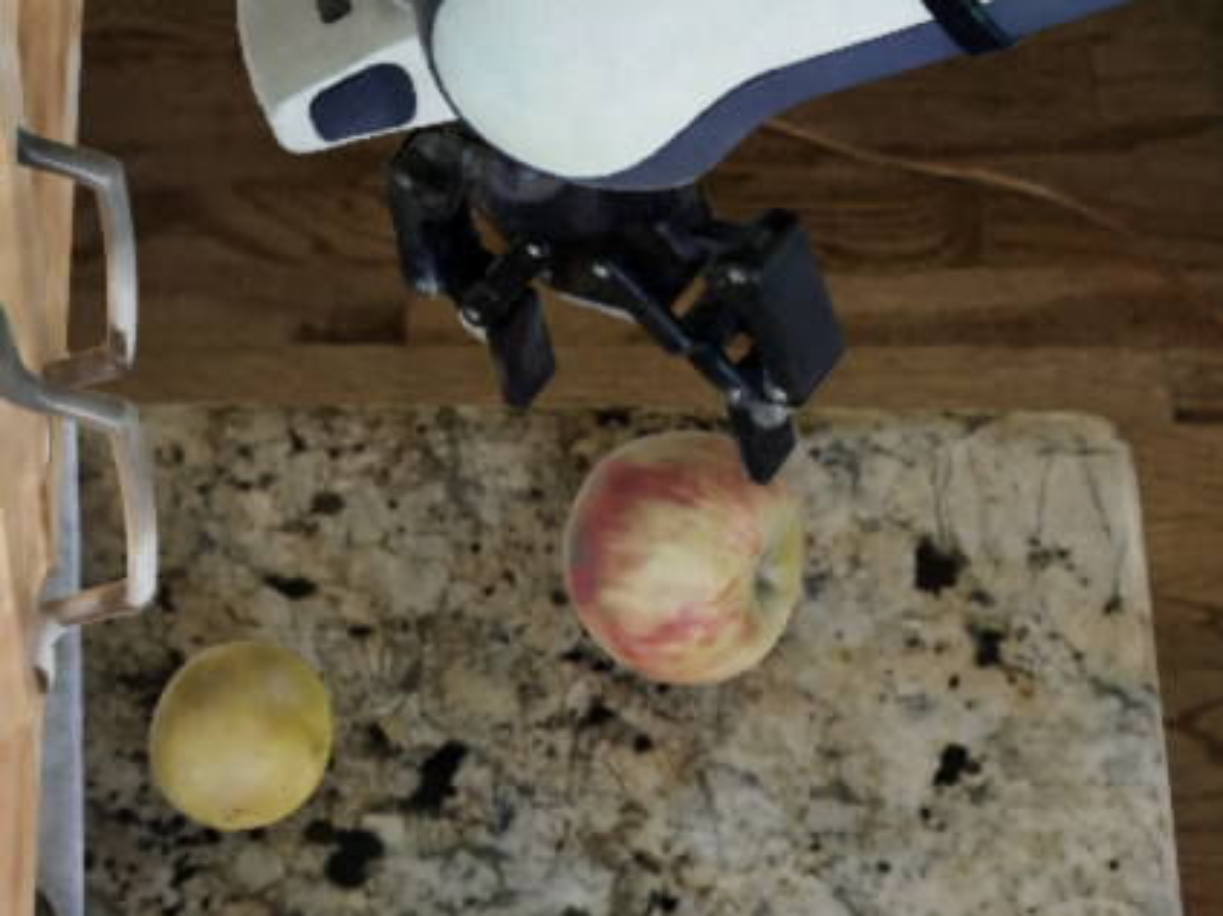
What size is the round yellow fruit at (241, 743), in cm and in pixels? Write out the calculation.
Physical size ≈ 6.1 cm
Edges: (241, 641), (241, 829)
Size in the image = 829 - 641 = 188 px
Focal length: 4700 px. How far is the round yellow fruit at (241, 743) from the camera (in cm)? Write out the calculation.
Distance = focal length * physical size / size in the image = 4700 * 6.1 / 188 = 152.5 cm
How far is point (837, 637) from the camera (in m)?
1.591
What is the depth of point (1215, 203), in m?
2.862
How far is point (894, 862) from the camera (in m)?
1.545
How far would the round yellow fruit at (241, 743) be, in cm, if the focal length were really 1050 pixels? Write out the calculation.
Distance = focal length * physical size / size in the image = 1050 * 6.1 / 188 = 34.1 cm
